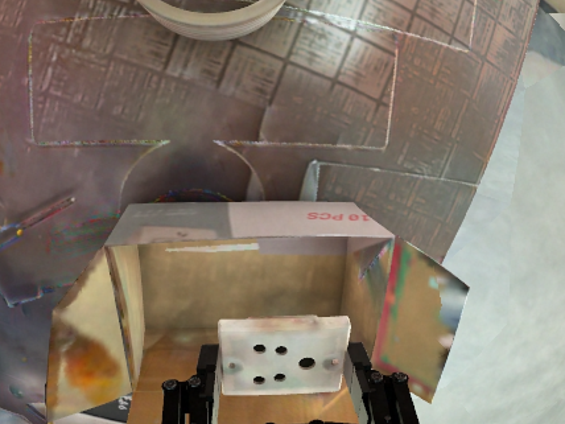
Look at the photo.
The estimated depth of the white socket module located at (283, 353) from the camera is 0.17 m.
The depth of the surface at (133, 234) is 0.19 m.
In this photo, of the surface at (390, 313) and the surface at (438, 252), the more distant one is the surface at (438, 252).
